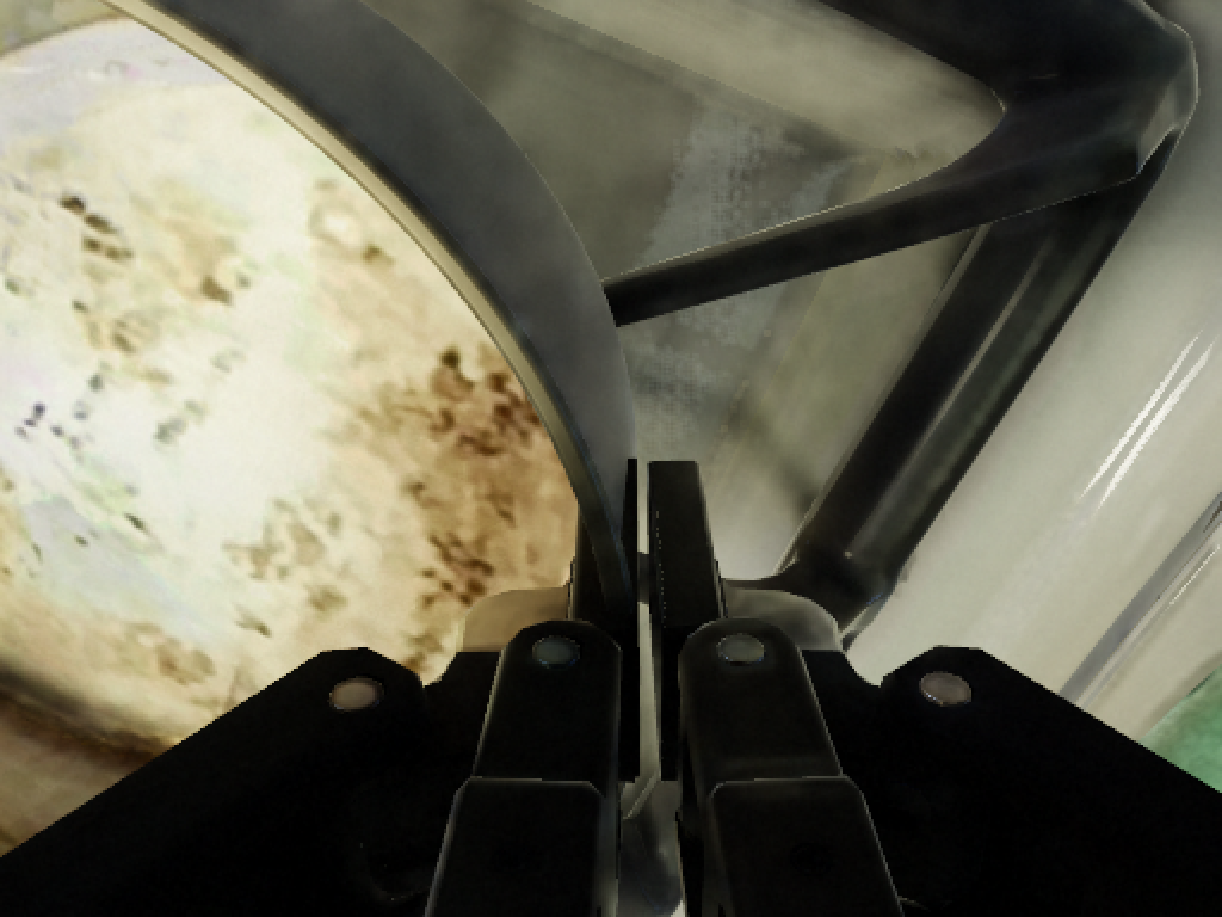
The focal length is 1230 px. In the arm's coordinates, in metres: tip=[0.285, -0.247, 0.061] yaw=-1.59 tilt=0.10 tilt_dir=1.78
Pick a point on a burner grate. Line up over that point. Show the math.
Burner grate: at (1006, 299)
Where the gripper would land: (677, 249)
Offset right in the image ≈ 0.058 m
Offset up in the image ≈ 0.006 m, ignoring height (the point only appears below the landing spot because of the viewpoint)
Image right, in the arm's axes = (cos(yaw), sin(yaw)) = (cos(-1.59), sin(-1.59)) = (-0.019, -1.000)
Image up, in the arm's axes = (-sin(yaw), cos(yaw)) = (1.000, -0.019)
Move = offset right · image right + offset up · image up = 0.058 · (-0.019, -1.000) + 0.006 · (1.000, -0.019) = (0.005, -0.058) m
Target = tip + move = (0.285, -0.247) + (0.005, -0.058) = (0.290, -0.305) m
Length of the move = √(0.005² + (-0.058)²) = 0.058 m
Lined up before moving (within 0.02 m)? 0.058 ≥ 0.02, so no
